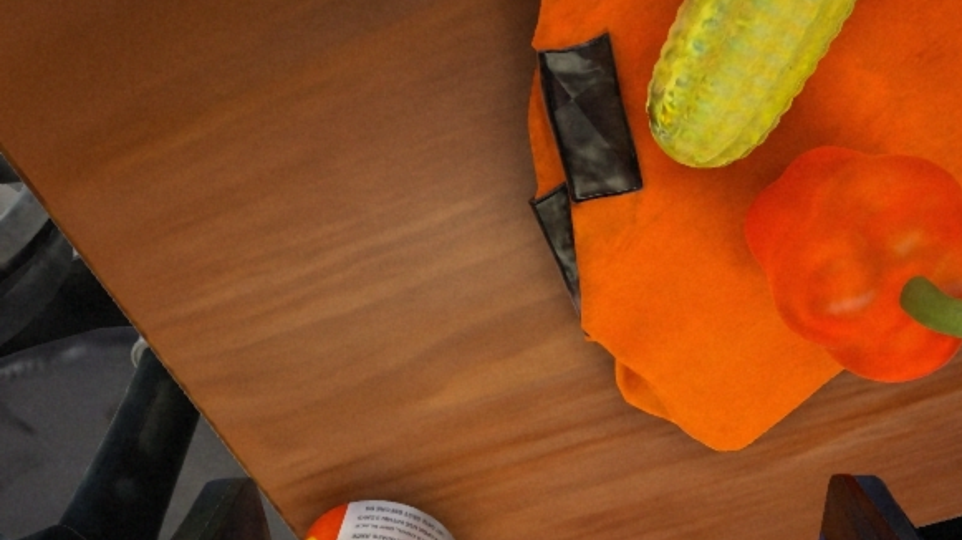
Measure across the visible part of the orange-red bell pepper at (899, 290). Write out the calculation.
Actual size: about 4.9 cm
Edges: (860, 152), (923, 375)
Size in pixels = sqrt((923 - 860)^2 + (375 - 152)^2) = 232 px
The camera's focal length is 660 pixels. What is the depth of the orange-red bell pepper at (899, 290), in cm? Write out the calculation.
Distance = focal length * actual size / size in pixels = 660 * 4.9 / 232 = 13.9 cm
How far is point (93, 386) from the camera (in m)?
0.517
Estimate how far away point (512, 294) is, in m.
0.215
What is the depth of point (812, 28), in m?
0.136
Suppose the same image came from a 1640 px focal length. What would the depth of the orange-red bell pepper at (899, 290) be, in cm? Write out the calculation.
Distance = focal length * actual size / size in pixels = 1640 * 4.9 / 232 = 34.6 cm
